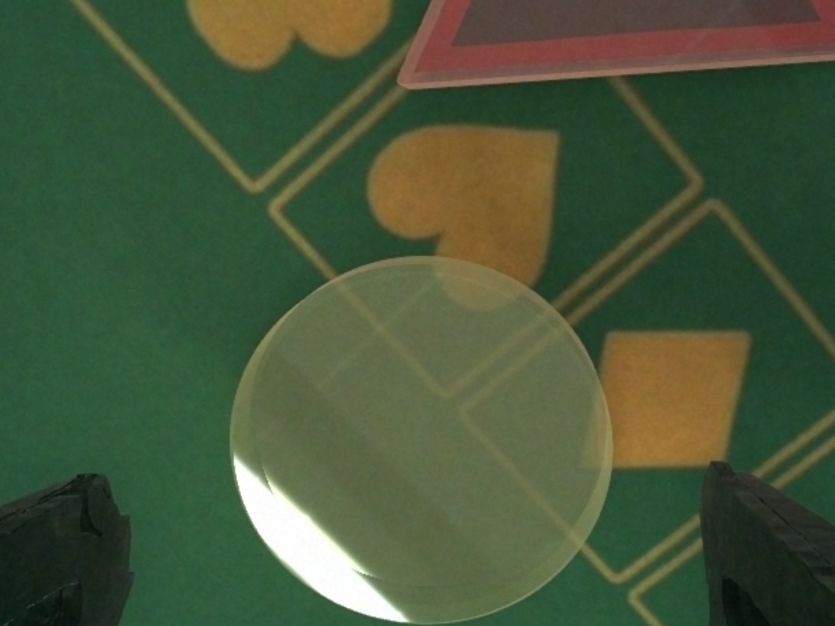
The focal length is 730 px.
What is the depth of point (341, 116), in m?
0.11
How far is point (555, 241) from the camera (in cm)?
11.8
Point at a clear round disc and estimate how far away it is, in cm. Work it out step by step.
Position in the image: (446, 449)
Opposite edges: (253, 526), (590, 358)
Apparent span = √((590 − 253)² + (526 − 358)²) = 377 px
Real span ≈ 6.0 cm
Distance = focal length × real span ÷ apparent span = 730 × 6.0 ÷ 377 = 11.6 cm
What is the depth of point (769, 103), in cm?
11.4
